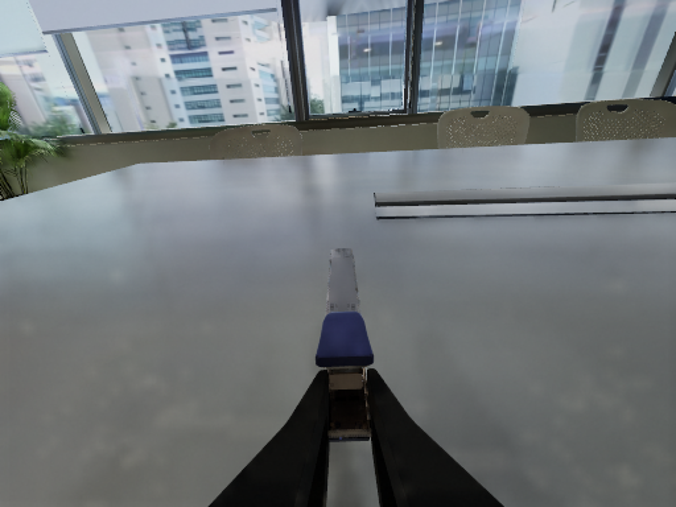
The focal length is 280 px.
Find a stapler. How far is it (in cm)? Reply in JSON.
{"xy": [347, 396], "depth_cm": 9.9}
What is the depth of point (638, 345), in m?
0.196
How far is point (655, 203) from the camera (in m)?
0.419
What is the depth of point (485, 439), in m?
0.149
